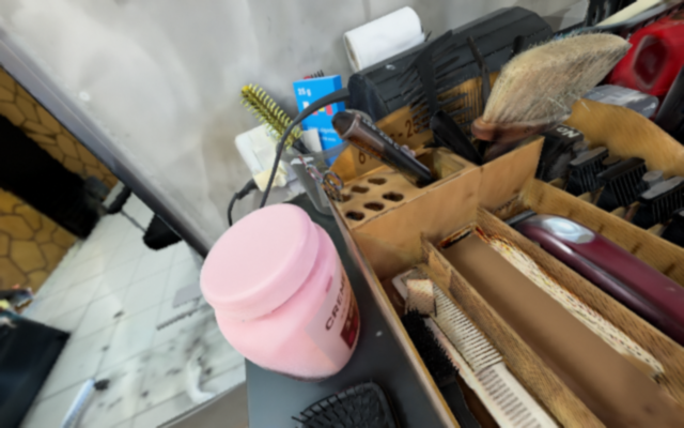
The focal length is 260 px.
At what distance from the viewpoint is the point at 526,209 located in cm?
34.0

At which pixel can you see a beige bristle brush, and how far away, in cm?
(548, 74), 20.7 cm

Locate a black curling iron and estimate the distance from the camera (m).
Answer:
(360,139), 0.222 m

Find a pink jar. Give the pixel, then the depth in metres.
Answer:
(286, 348), 0.189 metres

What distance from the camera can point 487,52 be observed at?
1.108ft

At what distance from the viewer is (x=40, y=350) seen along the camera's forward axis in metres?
0.501

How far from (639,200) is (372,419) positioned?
318 mm

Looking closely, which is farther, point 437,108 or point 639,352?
point 437,108

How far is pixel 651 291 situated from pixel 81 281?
746 mm

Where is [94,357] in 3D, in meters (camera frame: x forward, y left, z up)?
(0.559, 0.541, -0.314)

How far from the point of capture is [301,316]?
187 millimetres

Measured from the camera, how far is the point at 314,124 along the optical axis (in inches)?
16.06

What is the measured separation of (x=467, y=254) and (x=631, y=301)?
137mm

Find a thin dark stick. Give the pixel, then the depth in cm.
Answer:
(470, 42), 27.8 cm

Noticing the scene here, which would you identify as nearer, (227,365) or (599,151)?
(599,151)

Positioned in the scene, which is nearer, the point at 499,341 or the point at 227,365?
the point at 499,341

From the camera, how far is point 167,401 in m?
0.745

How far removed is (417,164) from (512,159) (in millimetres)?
109

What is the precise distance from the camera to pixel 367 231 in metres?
0.261

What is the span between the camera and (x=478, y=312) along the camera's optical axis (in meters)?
0.242

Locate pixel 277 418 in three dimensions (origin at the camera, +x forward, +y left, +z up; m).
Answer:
(0.251, 0.063, -0.201)

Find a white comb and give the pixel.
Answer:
(511, 413)
